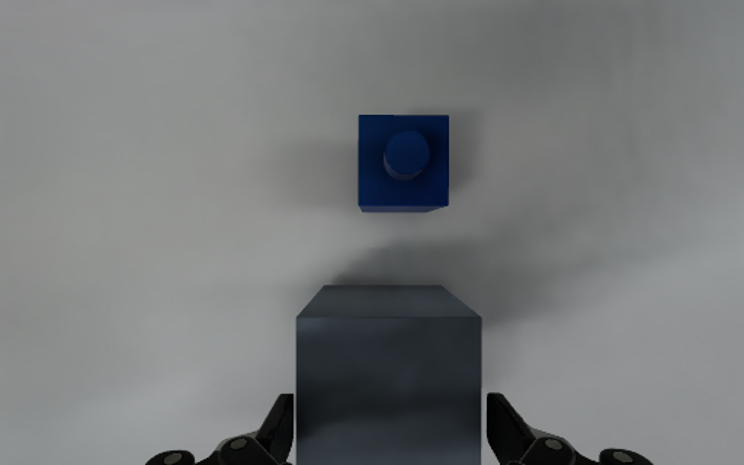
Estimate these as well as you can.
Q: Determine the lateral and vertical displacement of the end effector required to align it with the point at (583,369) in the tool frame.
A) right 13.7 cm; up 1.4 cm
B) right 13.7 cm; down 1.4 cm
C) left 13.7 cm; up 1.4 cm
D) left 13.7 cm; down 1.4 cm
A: B)
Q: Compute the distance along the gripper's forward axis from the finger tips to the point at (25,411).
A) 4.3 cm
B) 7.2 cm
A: B)
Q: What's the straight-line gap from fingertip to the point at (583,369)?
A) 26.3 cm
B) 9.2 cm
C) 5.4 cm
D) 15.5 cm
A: D)
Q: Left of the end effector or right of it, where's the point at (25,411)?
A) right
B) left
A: B)
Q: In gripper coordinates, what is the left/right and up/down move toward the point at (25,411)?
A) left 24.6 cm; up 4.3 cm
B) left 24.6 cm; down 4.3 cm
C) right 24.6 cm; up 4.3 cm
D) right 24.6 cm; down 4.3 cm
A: B)
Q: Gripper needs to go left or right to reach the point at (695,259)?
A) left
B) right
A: B)
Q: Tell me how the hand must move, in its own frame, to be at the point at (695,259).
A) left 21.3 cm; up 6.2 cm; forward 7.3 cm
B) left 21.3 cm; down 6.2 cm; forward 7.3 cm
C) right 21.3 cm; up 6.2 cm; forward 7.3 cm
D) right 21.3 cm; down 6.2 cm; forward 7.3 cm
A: C)
